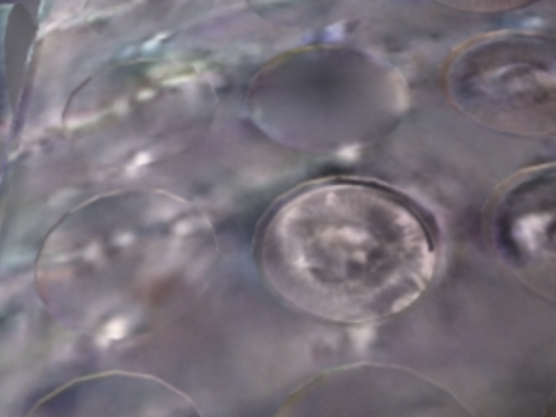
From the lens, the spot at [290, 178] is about 24.7 centimetres away.
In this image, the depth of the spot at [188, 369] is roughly 20.8 centimetres.
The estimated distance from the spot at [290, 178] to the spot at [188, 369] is 6.6 centimetres.
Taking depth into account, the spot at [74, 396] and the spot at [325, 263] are 7.2 centimetres apart.
